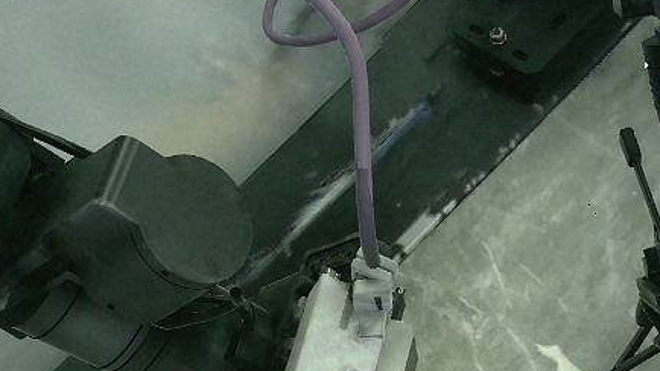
- What's the camera's distance to pixel (x=234, y=367), in m? A rough figure will do.
- 1.2 m.
- what depth is pixel (x=192, y=41) at
(Unit: m) A rough figure will do.
- 1.8 m.
- Who is nearer to the camera, pixel (x=193, y=282) or pixel (x=584, y=274)?
- Pixel (x=193, y=282).
- Could you work out the distance between pixel (x=215, y=60) and pixel (x=350, y=286), in m? A rough figure will do.
- 0.7 m.
- I want to know how far pixel (x=567, y=81) is from pixel (x=234, y=367). (Unit: m) A rough figure will do.
- 0.6 m.
